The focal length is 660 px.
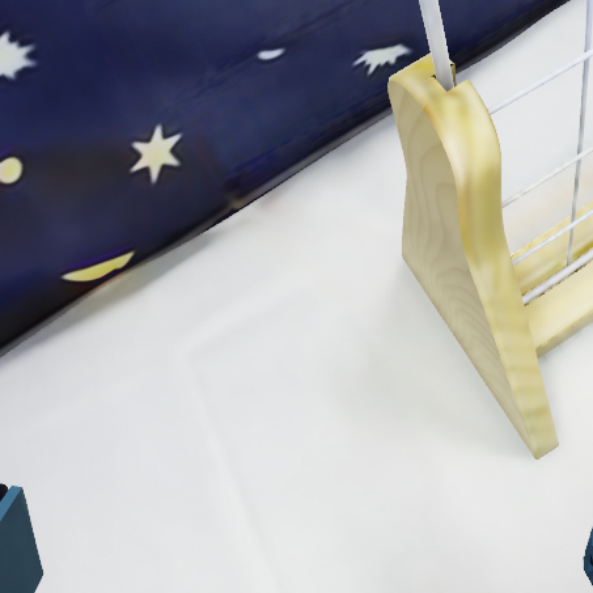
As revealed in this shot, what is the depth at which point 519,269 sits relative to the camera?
0.968 ft

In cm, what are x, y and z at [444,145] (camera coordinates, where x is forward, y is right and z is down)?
(13.5, 3.2, -3.2)

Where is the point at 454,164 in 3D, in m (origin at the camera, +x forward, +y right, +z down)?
(0.136, 0.034, -0.028)

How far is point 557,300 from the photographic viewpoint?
0.284m

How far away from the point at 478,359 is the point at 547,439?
0.049m

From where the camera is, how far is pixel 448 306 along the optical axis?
0.903 ft

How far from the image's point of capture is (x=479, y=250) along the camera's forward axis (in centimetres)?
17.3

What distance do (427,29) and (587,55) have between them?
0.059 meters

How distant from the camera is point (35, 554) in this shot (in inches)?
4.12

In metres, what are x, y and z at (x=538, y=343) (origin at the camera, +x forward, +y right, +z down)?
(0.280, 0.107, 0.024)

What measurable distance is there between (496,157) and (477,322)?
0.096m

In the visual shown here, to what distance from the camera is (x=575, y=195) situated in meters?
0.226

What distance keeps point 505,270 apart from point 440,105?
0.220 ft

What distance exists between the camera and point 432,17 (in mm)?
118

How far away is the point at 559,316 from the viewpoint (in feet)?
0.923

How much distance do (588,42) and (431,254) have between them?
0.342ft

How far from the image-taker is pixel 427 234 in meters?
0.221
